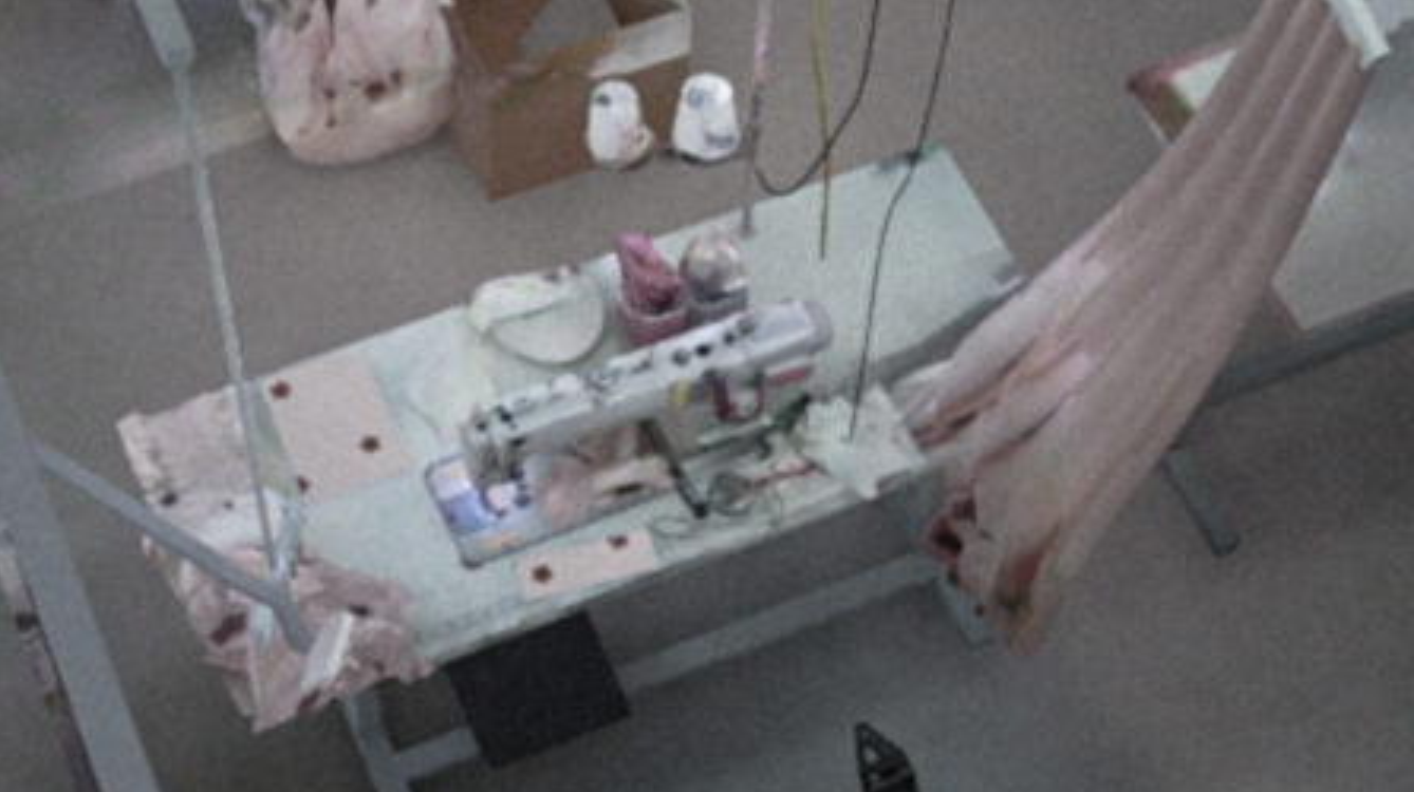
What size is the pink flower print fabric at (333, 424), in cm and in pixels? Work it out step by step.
Actual size ≈ 16.4 cm
Edges: (282, 444), (386, 405)
Size in the image = √((386 - 282)² + (444 - 405)²) = 111 px
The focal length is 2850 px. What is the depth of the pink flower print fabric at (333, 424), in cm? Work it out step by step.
Distance from the camera = focal length × actual size / size in the image = 2850 × 16.4 / 111 = 421.1 cm
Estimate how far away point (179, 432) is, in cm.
419.9
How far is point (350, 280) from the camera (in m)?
5.30
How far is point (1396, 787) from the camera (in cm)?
473.3
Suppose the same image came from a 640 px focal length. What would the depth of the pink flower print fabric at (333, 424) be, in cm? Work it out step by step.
Distance from the camera = focal length × actual size / size in the image = 640 × 16.4 / 111 = 94.6 cm
